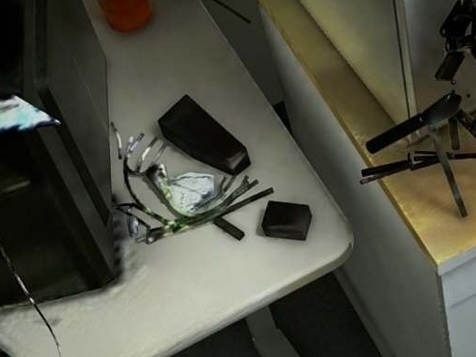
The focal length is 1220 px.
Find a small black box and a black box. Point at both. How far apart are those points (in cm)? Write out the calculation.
Small black box: pixel (287, 216), depth ≈ 176.0 cm
Black box: pixel (219, 153), depth ≈ 183.6 cm
Gap across the image ≈ 13.5 cm
Depth gap = 183.6 − 176.0 = 7.6 cm
Distance = √(gap across the image² + depth gap²) = √(13.5² + 7.6²) = 15.5 cm
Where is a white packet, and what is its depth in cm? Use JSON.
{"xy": [194, 186], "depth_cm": 184.9}
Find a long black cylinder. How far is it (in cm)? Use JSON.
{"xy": [431, 113], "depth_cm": 139.0}
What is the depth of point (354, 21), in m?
1.607
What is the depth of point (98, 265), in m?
1.735
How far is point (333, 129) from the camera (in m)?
1.843
